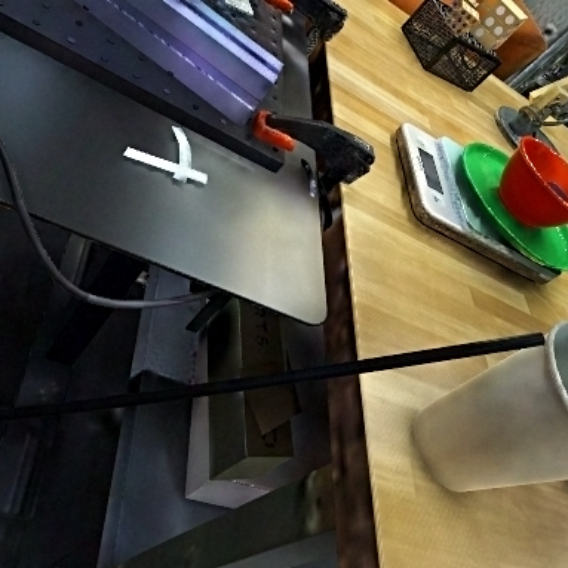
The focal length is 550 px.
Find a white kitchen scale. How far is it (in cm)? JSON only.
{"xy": [427, 189], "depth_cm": 55.6}
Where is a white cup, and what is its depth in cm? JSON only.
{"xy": [454, 430], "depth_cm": 34.5}
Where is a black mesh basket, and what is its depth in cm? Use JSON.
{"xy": [441, 43], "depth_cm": 78.5}
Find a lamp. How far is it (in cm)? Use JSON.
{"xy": [530, 125], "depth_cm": 81.1}
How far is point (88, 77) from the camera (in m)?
0.40
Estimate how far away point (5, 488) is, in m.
0.81
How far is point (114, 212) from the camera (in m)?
0.35
